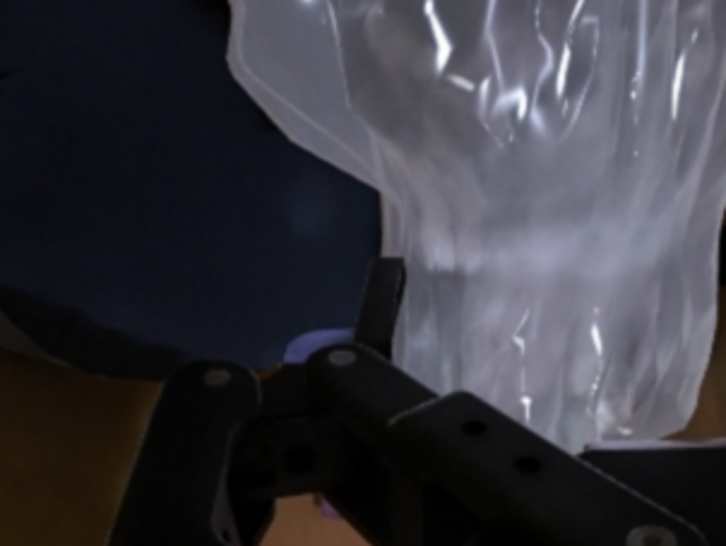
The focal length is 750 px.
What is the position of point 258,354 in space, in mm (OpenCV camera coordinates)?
(-33, 26, 236)

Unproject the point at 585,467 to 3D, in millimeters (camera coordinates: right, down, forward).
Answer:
(24, 22, 80)

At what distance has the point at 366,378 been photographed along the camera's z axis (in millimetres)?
107

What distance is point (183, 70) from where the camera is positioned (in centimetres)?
17.3

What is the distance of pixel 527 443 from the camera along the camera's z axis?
0.278ft

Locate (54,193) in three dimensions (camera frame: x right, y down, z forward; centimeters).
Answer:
(-8.2, -2.0, 18.7)

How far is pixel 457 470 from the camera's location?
0.083 m

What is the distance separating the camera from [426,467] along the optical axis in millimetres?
88

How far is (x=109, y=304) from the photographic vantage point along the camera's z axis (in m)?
0.214

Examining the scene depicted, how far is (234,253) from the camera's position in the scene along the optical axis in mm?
207

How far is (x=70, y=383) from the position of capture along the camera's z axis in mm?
254

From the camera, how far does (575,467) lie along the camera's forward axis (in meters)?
0.080

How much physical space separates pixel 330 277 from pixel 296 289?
0.011 meters
